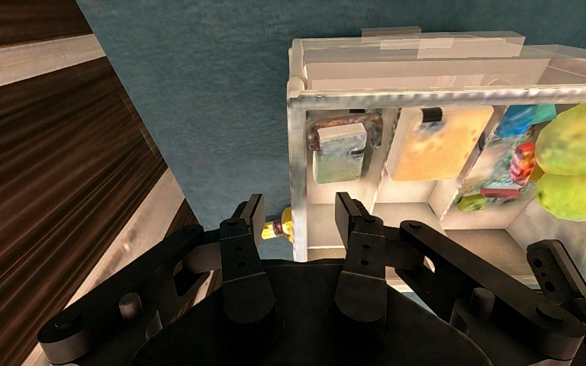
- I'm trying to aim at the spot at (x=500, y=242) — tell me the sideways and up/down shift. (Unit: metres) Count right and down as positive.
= (0.187, 0.057)
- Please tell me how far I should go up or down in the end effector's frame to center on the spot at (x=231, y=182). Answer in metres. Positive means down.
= 0.072
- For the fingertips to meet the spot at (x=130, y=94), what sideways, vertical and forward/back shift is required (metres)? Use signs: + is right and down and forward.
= (-0.235, -0.076, 0.213)
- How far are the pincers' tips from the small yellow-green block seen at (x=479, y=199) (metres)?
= 0.157
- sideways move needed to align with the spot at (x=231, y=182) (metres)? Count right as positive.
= -0.120
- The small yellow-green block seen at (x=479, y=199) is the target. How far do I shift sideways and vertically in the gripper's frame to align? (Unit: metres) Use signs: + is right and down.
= (0.150, 0.011)
